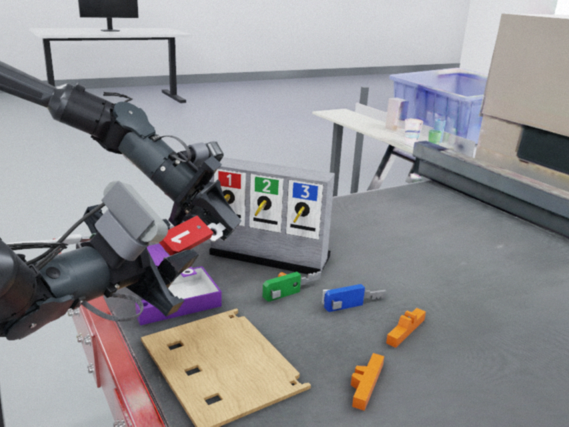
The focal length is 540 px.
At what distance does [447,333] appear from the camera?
827 millimetres

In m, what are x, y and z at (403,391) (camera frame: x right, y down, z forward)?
(0.155, 0.232, 0.703)

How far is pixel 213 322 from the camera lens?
2.663ft

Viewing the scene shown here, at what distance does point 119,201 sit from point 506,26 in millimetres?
1207

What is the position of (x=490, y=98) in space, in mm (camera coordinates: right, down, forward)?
(555, -310, 1458)

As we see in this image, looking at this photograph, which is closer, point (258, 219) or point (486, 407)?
point (486, 407)

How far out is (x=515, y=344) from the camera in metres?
0.810

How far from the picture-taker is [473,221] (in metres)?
1.233

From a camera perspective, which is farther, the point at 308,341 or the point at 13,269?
the point at 308,341

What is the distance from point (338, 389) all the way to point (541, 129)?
0.974 meters

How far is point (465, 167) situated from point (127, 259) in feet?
3.397

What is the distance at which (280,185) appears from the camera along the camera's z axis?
3.055 feet

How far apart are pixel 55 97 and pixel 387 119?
4.757ft

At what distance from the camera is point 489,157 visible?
150.3 cm

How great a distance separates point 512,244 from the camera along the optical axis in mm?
1132

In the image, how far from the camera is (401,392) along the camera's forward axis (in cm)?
70.1
